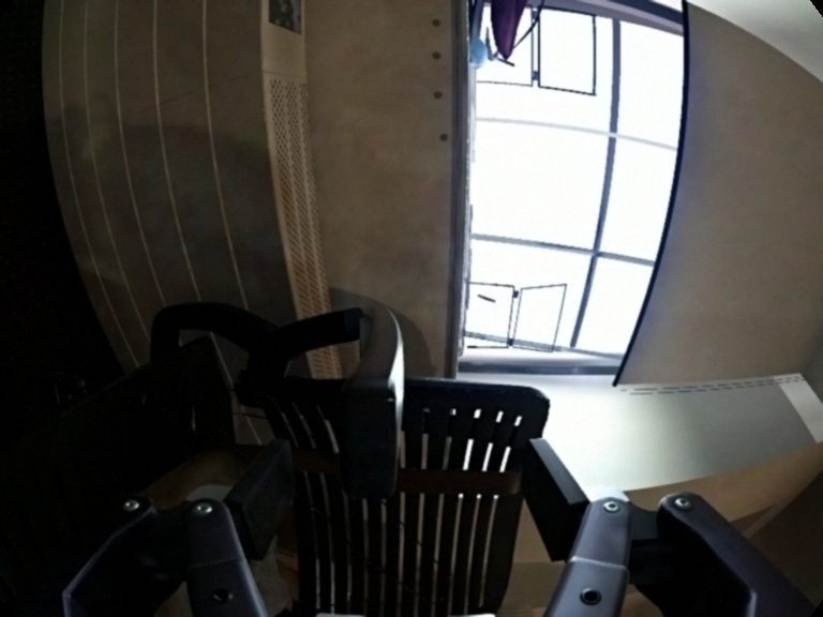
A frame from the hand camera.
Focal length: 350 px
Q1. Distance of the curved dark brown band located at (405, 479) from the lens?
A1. 14.0 inches.

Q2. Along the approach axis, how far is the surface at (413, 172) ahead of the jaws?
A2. 12.0 inches.

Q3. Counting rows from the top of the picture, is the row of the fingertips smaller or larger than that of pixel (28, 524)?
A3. Smaller.

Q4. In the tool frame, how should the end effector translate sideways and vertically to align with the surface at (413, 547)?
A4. 0.1 inches to the right and 12.3 inches down.

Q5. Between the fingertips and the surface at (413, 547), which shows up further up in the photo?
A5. The fingertips.

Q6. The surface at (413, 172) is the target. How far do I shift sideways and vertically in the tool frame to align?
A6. 0.1 inches to the right and 7.1 inches up.

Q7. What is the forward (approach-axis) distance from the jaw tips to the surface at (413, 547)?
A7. 10.0 inches.

